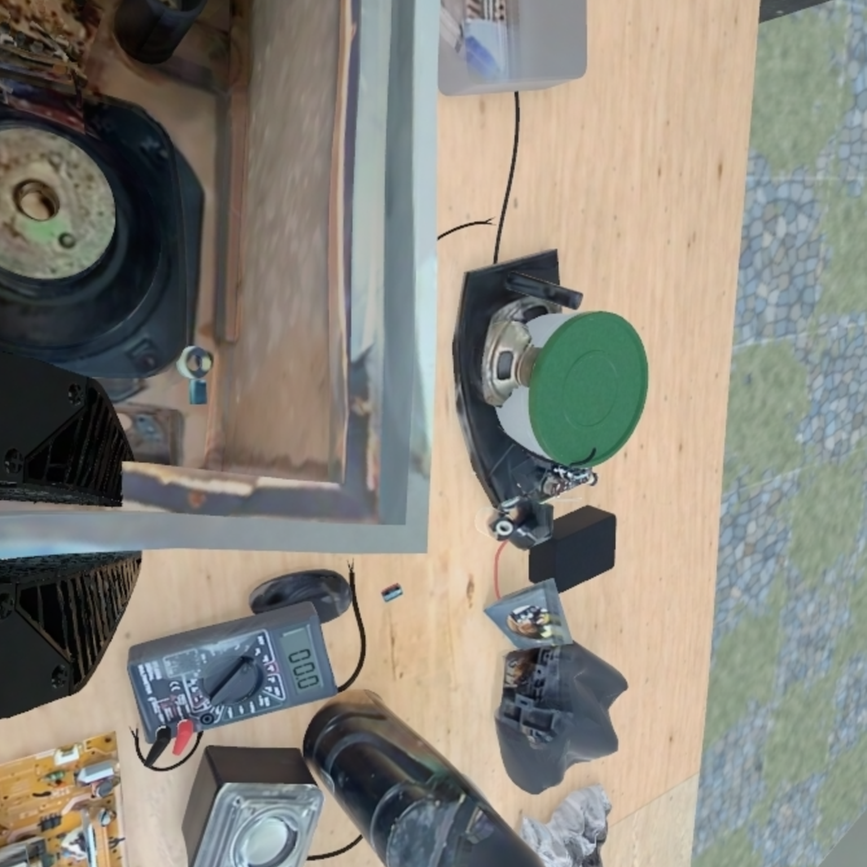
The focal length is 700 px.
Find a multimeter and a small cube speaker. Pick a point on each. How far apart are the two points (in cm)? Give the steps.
Multimeter: pixel (201, 681), depth ≈ 44.0 cm
Small cube speaker: pixel (237, 819), depth ≈ 43.5 cm
Gap in the image plane ≈ 8.8 cm
Depth gap = 44.0 − 43.5 = 0.5 cm
Distance = √(gap in the image plane² + depth gap²) = √(8.8² + 0.5²) = 8.8 cm
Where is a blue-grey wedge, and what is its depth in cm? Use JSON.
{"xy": [530, 604], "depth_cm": 55.5}
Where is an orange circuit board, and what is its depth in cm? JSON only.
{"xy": [26, 837], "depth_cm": 43.3}
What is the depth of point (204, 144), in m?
0.35
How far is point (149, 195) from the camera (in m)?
0.33
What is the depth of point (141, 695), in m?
0.43
